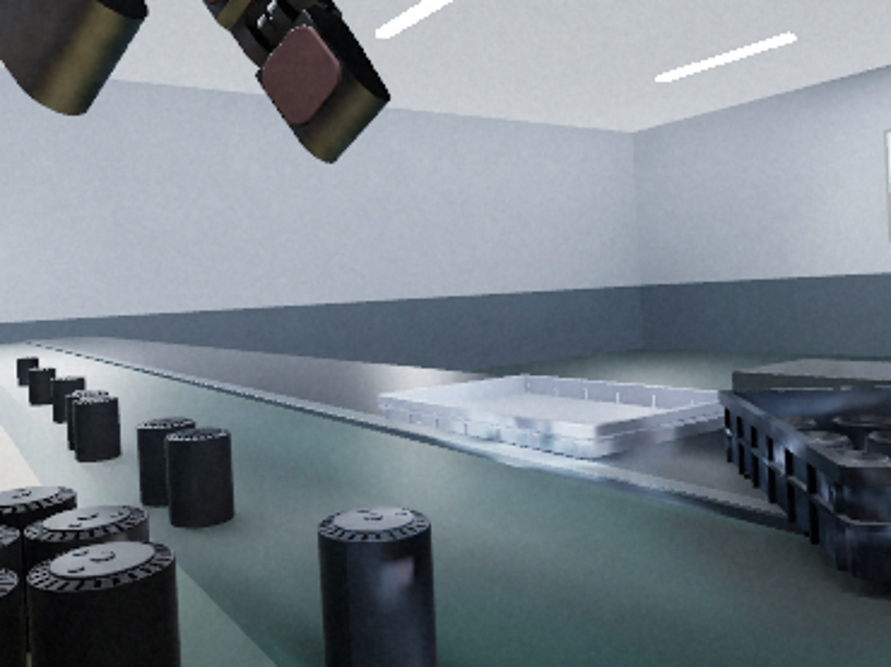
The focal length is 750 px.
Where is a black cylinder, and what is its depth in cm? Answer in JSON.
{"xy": [213, 468], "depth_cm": 69.1}
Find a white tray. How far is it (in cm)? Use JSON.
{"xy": [608, 405], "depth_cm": 114.6}
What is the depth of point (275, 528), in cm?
67.6
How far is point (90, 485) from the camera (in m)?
0.839
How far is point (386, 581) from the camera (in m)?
0.374
